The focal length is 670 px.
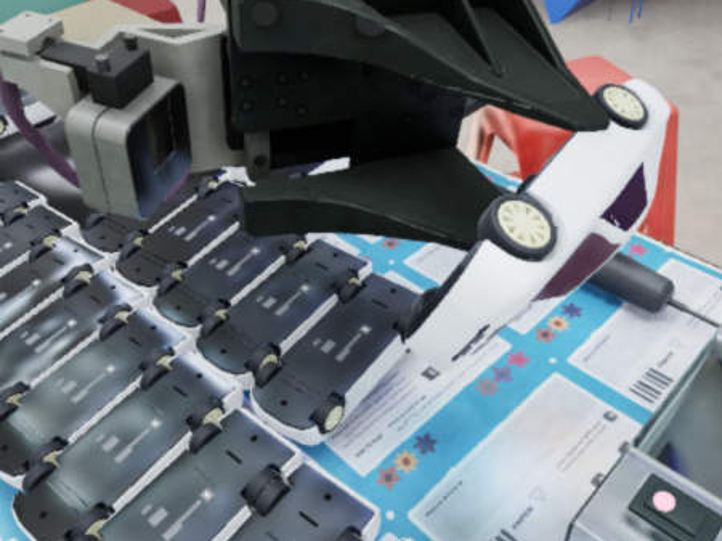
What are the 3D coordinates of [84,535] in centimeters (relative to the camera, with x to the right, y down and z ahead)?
(-13.4, 12.8, 32.1)

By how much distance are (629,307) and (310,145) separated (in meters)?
0.273

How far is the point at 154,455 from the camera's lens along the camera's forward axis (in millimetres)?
352

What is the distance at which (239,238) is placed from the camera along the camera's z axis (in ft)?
1.592

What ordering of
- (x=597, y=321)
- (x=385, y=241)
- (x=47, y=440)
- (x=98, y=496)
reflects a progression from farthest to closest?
(x=385, y=241) → (x=597, y=321) → (x=47, y=440) → (x=98, y=496)

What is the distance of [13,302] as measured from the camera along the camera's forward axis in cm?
45.1

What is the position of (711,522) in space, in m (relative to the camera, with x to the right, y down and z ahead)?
(0.098, 0.070, 0.189)

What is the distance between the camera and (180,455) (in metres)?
0.350

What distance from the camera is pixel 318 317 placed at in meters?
0.428

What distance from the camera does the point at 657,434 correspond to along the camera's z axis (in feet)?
0.777

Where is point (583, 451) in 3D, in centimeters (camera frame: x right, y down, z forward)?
(12.4, 10.1, 37.6)

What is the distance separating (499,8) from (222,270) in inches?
11.03

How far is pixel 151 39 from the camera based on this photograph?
9.34 inches

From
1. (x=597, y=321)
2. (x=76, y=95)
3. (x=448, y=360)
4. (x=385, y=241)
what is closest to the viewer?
(x=448, y=360)

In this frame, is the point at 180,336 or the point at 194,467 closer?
the point at 194,467

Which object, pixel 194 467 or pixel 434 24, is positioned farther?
pixel 194 467

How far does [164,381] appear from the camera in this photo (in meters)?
0.388

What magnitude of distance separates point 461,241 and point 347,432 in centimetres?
18.6

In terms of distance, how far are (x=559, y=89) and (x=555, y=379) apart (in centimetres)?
24.4

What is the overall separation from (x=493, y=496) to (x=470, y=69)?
0.240 metres

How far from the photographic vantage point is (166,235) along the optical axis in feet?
1.630

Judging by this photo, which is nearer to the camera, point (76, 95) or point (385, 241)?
point (76, 95)

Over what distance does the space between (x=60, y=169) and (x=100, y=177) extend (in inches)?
2.54
